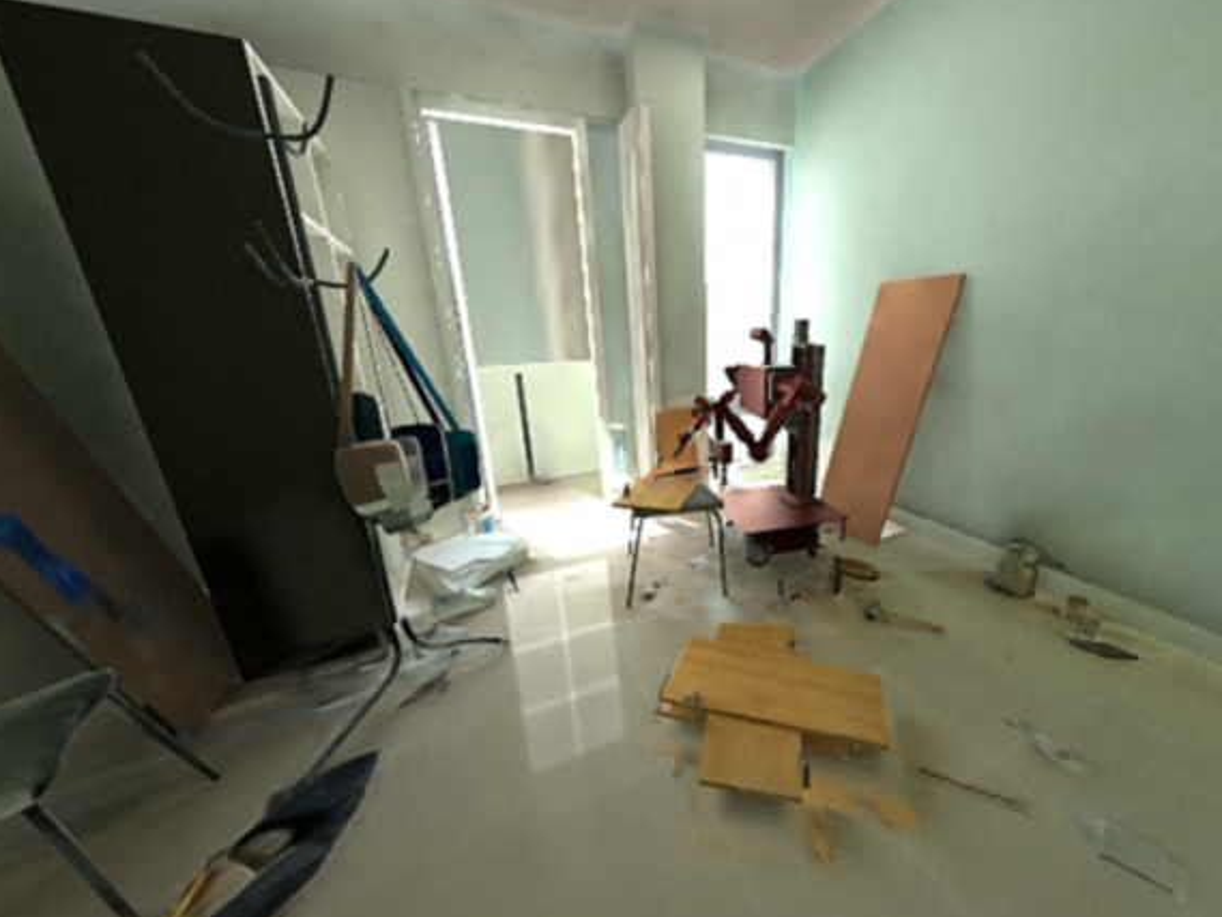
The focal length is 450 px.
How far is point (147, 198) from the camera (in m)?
1.25
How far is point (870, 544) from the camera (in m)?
2.50
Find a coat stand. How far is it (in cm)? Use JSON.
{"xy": [409, 471], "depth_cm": 125.5}
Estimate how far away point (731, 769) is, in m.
1.20
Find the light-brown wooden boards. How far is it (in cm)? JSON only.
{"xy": [769, 750], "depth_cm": 124.9}
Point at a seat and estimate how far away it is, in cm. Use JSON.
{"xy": [93, 694], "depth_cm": 104.5}
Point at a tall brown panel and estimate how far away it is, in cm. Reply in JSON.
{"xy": [898, 321], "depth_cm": 241.9}
